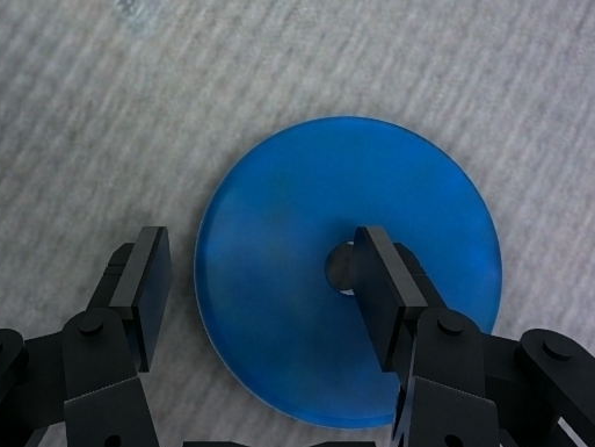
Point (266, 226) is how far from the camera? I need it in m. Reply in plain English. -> Point (266, 226) has a depth from the camera of 0.136m.
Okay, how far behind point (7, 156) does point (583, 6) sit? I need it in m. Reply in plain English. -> With point (7, 156) set to zero depth, point (583, 6) sits at 0.040m.
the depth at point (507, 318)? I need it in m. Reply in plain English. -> From the viewpoint of this photo, point (507, 318) is 0.163m away.
